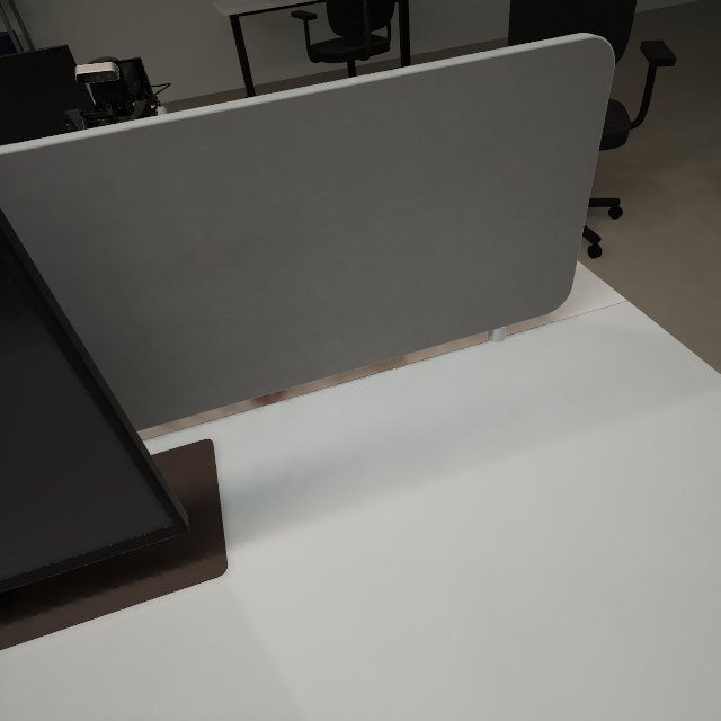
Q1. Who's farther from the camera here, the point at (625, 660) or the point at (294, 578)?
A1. The point at (294, 578).

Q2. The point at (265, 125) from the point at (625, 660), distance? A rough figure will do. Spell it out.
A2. Fifty-two centimetres.

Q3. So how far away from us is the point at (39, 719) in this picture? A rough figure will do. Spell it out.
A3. Forty-two centimetres.

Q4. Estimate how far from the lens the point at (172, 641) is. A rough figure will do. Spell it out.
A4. Forty-five centimetres.

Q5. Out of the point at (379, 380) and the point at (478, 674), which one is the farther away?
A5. The point at (379, 380).

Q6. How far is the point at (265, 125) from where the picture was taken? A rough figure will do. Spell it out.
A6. Forty-five centimetres.

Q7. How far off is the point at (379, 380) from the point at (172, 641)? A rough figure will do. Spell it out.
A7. Thirty-six centimetres.

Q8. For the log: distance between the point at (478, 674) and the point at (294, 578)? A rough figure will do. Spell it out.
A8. Seventeen centimetres.

